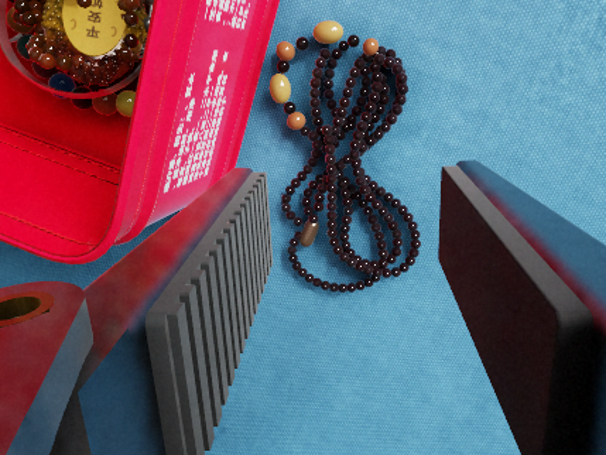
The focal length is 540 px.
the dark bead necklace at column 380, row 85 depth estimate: 15.7 centimeters
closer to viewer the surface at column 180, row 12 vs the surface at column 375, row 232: the surface at column 180, row 12
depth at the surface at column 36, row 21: 15.7 centimeters
